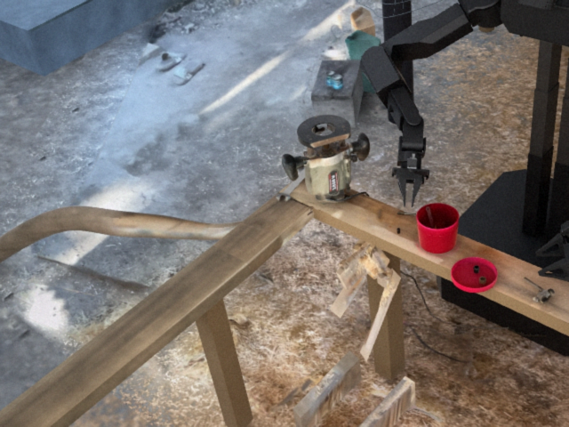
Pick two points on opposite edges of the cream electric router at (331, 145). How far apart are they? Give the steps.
Real size ≈ 24.2 cm
Opposite edges: (307, 189), (346, 119)
Apparent size = √((346 − 307)² + (189 − 119)²) = 80 px
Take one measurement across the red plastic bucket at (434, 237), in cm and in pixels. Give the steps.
Real size ≈ 14.3 cm
Opposite edges: (437, 202), (437, 253)
Apparent size = 253 − 202 = 51 px
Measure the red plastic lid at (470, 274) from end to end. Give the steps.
Real size ≈ 12.1 cm
Opposite edges: (450, 274), (497, 274)
Apparent size = 497 − 450 = 47 px
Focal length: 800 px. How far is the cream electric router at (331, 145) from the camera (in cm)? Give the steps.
Distance from the camera = focal length × real size / apparent size = 800 × 24.2 / 80 = 242.0 cm
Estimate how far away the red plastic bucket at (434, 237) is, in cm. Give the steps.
Distance from the camera = focal length × real size / apparent size = 800 × 14.3 / 51 = 224.3 cm
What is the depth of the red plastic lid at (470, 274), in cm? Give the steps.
Distance from the camera = focal length × real size / apparent size = 800 × 12.1 / 47 = 206.0 cm
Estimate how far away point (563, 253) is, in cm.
203.2
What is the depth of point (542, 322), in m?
2.01
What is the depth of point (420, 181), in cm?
218.2
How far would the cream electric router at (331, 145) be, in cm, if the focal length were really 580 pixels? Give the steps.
Distance from the camera = focal length × real size / apparent size = 580 × 24.2 / 80 = 175.4 cm
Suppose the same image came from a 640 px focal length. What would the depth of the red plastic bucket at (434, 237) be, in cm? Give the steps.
Distance from the camera = focal length × real size / apparent size = 640 × 14.3 / 51 = 179.5 cm
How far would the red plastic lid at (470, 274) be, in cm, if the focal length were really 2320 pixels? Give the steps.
Distance from the camera = focal length × real size / apparent size = 2320 × 12.1 / 47 = 597.3 cm
